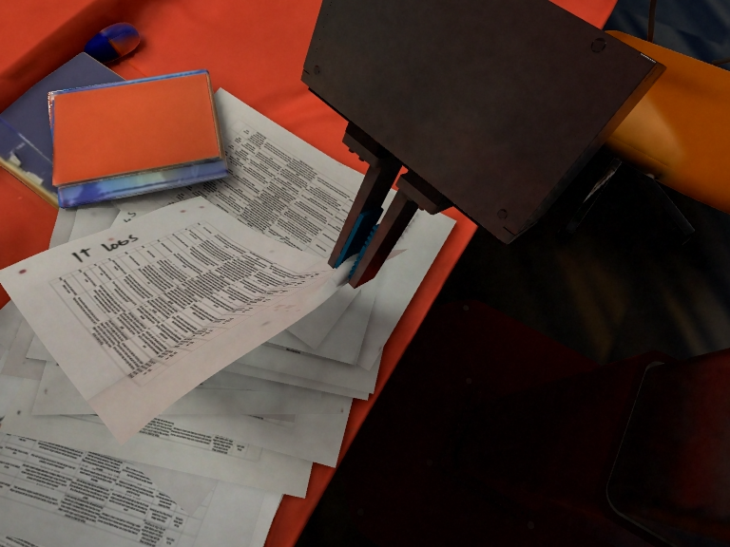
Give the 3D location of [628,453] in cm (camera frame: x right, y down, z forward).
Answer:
(19.3, 13.2, 30.5)

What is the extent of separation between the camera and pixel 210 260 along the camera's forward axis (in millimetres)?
419

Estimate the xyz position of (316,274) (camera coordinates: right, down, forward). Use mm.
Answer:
(-40, 1, 343)

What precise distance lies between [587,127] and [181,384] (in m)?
0.222

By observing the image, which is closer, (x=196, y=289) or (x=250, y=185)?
(x=196, y=289)

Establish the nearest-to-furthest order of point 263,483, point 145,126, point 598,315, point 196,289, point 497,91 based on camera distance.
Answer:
point 497,91 < point 196,289 < point 263,483 < point 145,126 < point 598,315

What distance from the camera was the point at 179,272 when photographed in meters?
0.404

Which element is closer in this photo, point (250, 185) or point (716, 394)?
point (716, 394)

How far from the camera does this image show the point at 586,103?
15.1 cm

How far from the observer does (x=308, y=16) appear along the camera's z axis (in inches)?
26.25

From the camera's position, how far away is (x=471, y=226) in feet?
1.734

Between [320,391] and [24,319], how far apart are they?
35.1 centimetres

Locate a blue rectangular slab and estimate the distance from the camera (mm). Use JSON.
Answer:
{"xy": [73, 191], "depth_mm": 494}

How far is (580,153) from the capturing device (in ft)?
0.515

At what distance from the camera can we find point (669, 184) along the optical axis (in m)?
0.919

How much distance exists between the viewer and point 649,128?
0.920 metres

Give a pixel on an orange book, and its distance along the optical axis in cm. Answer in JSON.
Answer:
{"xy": [111, 130], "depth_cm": 52.1}

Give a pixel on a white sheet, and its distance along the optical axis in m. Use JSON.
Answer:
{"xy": [253, 385], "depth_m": 0.452}

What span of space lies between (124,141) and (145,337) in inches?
12.44

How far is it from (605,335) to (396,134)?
4.091ft
